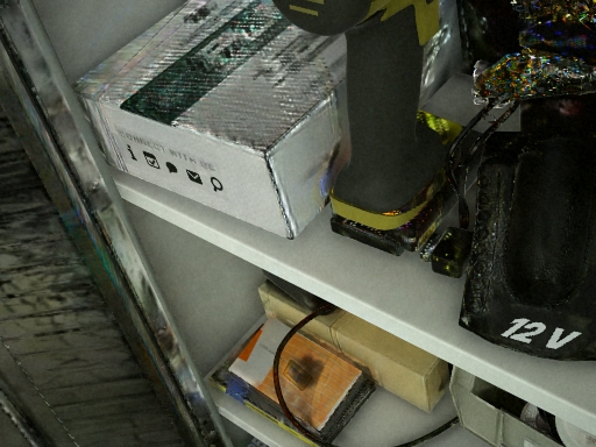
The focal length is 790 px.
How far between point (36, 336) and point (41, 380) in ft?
0.22

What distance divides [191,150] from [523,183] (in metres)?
0.22

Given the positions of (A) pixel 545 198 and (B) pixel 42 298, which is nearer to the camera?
(A) pixel 545 198

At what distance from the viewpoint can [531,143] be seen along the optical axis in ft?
1.48

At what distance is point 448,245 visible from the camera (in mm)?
490

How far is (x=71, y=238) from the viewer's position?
623mm

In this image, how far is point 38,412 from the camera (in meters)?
0.79

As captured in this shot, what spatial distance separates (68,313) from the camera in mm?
685

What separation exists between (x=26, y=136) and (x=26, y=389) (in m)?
0.32

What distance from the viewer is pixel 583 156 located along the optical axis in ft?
1.45

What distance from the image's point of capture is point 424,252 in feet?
1.64

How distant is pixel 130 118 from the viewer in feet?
1.83

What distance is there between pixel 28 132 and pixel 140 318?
22.0cm

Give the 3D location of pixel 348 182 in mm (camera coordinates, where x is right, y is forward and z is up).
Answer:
(32, 496, 26)

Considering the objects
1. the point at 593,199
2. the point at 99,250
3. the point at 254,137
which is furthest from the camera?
the point at 99,250

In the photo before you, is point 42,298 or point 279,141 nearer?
point 279,141

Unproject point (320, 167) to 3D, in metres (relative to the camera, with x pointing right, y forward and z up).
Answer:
(0.015, 0.521, 0.037)
